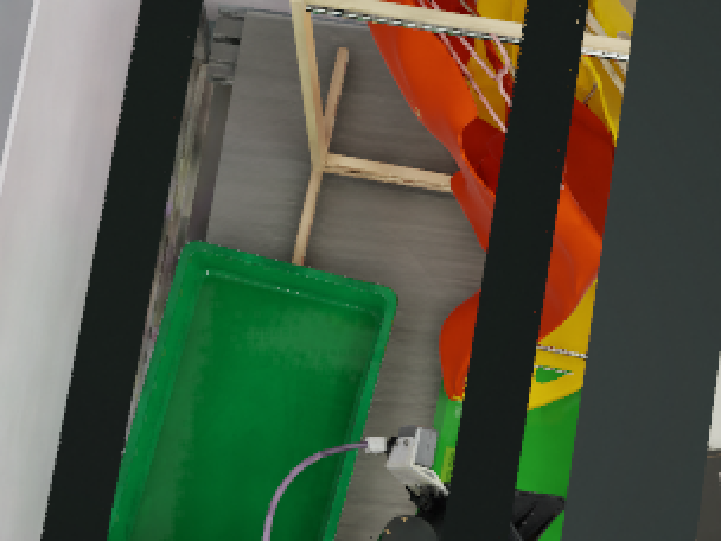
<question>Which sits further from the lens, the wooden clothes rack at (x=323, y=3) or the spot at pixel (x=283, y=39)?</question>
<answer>The spot at pixel (x=283, y=39) is further.</answer>
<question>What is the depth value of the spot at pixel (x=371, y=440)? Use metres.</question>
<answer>That's 4.21 meters.</answer>
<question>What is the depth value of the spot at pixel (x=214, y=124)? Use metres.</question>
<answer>Somewhere near 4.83 meters.</answer>
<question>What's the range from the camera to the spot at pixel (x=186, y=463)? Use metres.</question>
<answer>That's 4.67 meters.</answer>
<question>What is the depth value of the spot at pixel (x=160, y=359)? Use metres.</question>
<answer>Its depth is about 4.63 meters.</answer>
